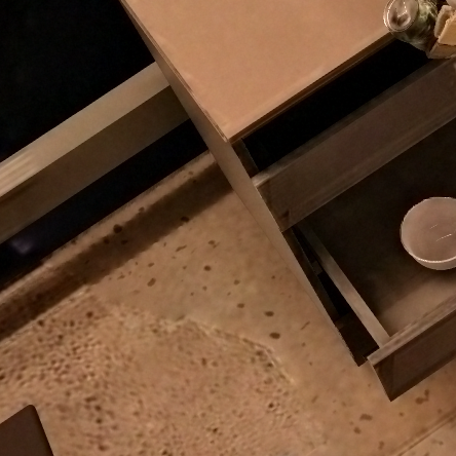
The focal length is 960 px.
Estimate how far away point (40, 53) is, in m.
2.038
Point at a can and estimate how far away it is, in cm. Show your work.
Position in the image: (411, 22)
Endpoints: (387, 3), (434, 27)
Size in the image = sqrt((434 - 387)^2 + (27 - 3)^2) = 53 px
Physical size ≈ 6.9 cm
Distance = focal length * physical size / size in the image = 960 * 6.9 / 53 = 125.0 cm
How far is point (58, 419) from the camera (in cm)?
216.1
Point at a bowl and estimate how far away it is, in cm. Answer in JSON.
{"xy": [444, 234], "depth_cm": 164.3}
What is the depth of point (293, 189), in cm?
146.0
